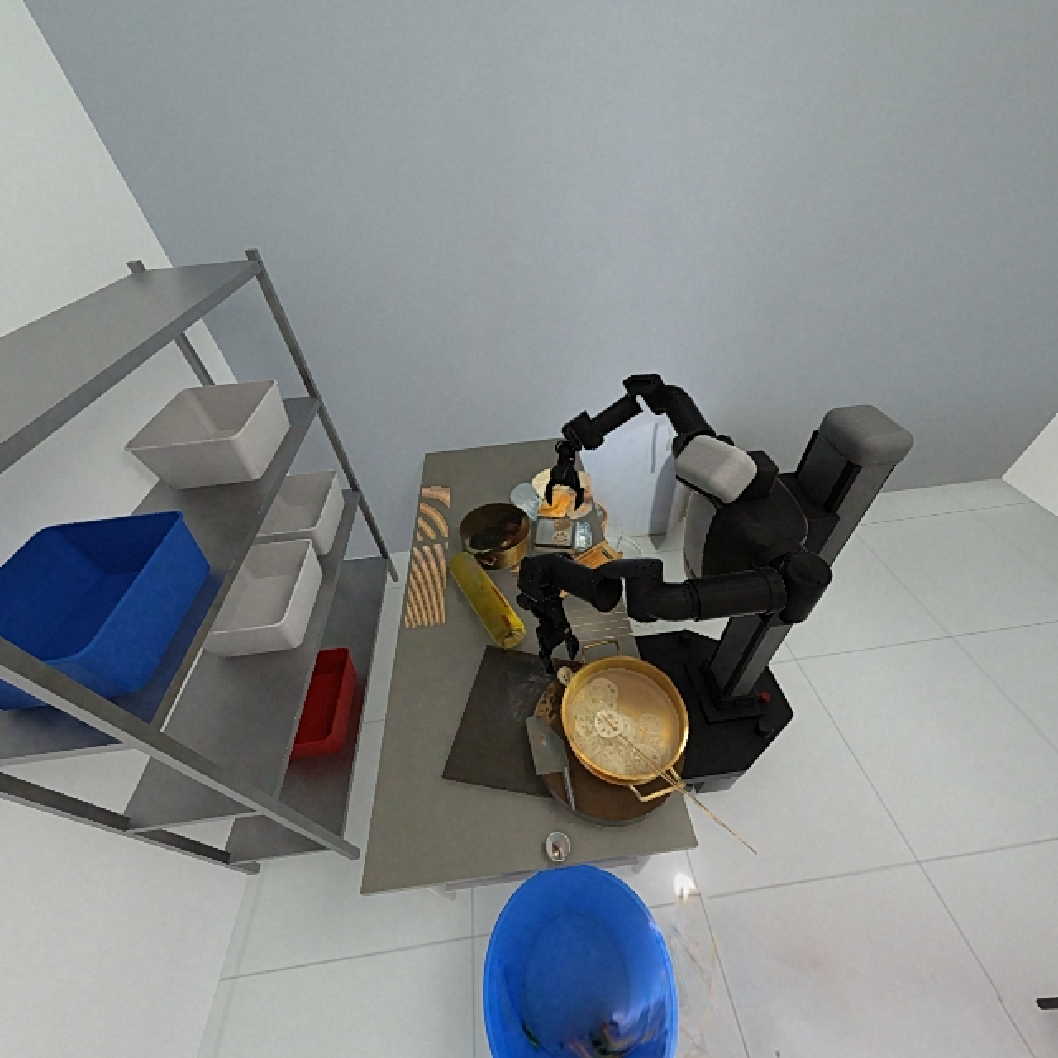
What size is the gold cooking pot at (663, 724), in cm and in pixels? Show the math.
Real span: about 30.9 cm
Opposite edges: (595, 774), (663, 672)
Span in the image = sqrt((663 - 595)^2 + (774 - 672)^2) = 123 px
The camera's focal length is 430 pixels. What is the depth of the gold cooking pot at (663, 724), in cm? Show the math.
Depth = focal length * real span / span in the image = 430 * 30.9 / 123 = 108.0 cm
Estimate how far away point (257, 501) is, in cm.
132.5
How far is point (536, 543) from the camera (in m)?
1.716
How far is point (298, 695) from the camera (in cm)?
139.8
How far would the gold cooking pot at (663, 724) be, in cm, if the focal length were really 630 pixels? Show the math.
Depth = focal length * real span / span in the image = 630 * 30.9 / 123 = 158.3 cm
